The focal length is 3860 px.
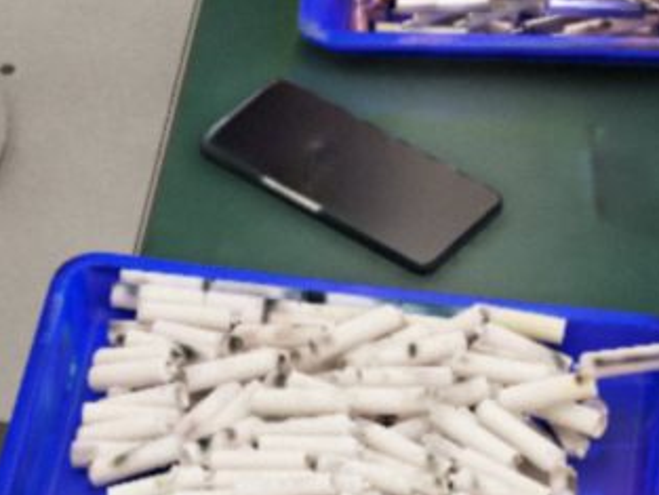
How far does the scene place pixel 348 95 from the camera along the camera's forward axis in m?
2.244

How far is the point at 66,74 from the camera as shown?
294.8cm

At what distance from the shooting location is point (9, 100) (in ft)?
9.600

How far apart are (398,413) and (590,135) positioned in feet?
0.947

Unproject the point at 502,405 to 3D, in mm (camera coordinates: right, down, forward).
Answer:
(89, 82, 2002)

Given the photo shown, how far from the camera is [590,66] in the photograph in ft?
7.436

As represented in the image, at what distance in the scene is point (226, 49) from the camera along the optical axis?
2272mm

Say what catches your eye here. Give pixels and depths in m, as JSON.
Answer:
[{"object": "black phone", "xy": [405, 196], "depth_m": 2.169}]

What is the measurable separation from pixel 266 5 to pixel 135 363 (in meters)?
0.342

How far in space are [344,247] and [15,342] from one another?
635mm

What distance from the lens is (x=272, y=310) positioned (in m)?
2.068

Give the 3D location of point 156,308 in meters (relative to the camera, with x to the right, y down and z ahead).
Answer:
(-0.093, 0.033, 2.071)

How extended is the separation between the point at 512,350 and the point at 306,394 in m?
0.120

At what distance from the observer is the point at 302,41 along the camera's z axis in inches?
89.71

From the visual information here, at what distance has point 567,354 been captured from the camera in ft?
6.830
